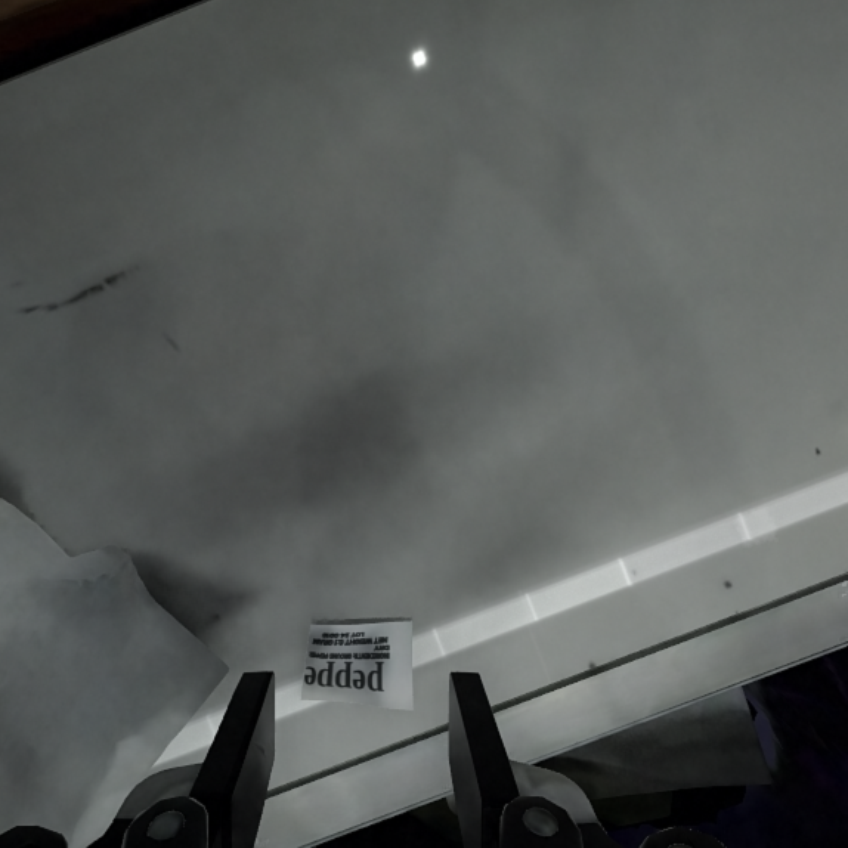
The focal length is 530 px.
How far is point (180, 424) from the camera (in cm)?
14.1
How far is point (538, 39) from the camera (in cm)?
13.8
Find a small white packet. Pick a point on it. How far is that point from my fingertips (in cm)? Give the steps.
Where the fingertips would meet: pixel (361, 709), depth ≈ 12.5 cm
Small white packet: pixel (342, 656), depth ≈ 14.0 cm
Ahead = object depth - fingertip depth = 14.0 - 12.5 = 1.5 cm
Right of the fingertips ≈ -0.6 cm
Down from the fingertips ≈ -0.5 cm
Straight-line distance = √(ahead² + right² + down²) = √(1.5² + (-0.6)² + (-0.5)²) = 1.7 cm
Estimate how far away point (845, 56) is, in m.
0.138
